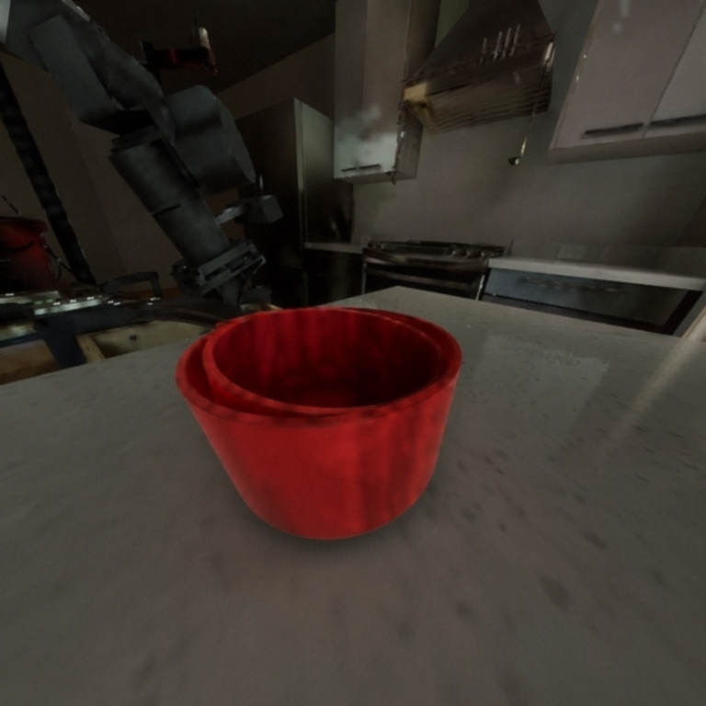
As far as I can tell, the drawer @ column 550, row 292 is 43 inches from the camera.
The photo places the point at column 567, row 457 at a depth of 3 inches.
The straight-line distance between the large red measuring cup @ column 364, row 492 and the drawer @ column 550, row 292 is 56 inches.
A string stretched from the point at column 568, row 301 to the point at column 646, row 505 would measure 54 inches.
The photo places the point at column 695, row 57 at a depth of 34 inches.
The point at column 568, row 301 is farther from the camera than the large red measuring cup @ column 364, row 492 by 40 inches.
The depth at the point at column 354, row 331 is 4 inches.
